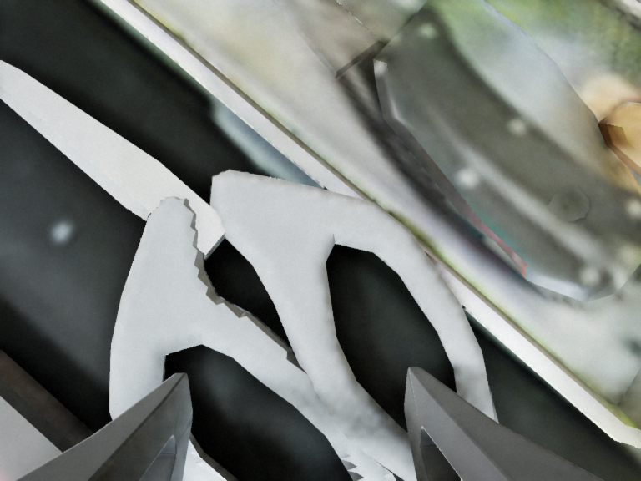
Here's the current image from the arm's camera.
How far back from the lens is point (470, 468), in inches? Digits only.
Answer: 2.9
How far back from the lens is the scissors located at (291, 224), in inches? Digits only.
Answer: 4.9
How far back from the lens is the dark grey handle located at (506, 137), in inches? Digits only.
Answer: 5.9
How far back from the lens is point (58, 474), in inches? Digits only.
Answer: 2.5
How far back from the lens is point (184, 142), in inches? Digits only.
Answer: 5.8
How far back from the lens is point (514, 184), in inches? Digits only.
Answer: 5.8
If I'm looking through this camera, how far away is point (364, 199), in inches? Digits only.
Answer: 5.1
